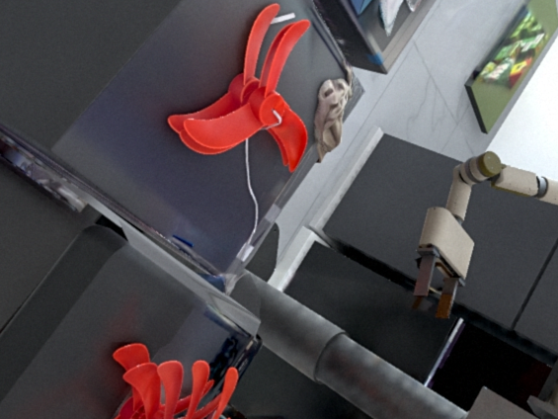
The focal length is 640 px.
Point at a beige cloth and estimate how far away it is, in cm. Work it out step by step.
Location: (330, 129)
Edge pixels: (319, 162), (343, 60)
Size in the image = sqrt((343 - 319)^2 + (162 - 60)^2) = 105 px
Real size: about 25.8 cm
Depth = focal length * real size / size in the image = 640 * 25.8 / 105 = 157.3 cm
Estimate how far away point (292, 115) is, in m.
1.323
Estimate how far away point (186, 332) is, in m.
1.254
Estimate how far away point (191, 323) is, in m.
1.256
